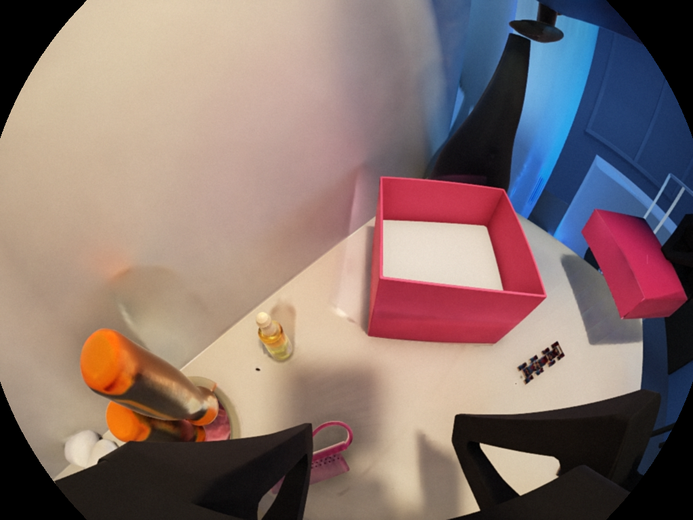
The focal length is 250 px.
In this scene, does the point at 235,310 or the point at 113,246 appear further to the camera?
the point at 235,310

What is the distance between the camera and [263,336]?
0.453ft

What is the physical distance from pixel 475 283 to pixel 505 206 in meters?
0.07

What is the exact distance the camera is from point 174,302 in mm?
122

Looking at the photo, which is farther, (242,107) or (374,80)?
(374,80)

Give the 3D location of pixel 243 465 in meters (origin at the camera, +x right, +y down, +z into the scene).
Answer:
(-0.016, 0.032, 0.028)

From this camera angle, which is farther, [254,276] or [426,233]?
[426,233]

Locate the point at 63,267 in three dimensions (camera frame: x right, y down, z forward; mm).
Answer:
(-121, 3, 59)

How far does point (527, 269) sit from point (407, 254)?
87mm

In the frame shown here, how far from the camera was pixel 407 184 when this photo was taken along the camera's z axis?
0.590 ft

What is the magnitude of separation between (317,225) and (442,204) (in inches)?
4.03

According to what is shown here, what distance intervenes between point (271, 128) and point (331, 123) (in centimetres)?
4.4

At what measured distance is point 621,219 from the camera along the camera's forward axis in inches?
5.29

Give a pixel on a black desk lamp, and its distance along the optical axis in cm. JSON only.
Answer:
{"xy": [495, 115], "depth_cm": 16.1}

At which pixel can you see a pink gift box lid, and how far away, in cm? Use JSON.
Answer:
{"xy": [614, 235], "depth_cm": 12.3}

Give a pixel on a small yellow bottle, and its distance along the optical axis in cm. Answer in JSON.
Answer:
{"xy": [277, 351], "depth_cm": 14.9}

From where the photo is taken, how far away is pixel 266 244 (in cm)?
16.0

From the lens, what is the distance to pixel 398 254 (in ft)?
0.59

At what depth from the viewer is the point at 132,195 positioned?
7.6 cm

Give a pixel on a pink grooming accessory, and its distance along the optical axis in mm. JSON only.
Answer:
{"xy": [328, 464], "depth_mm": 109}

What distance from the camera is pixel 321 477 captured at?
0.10 metres
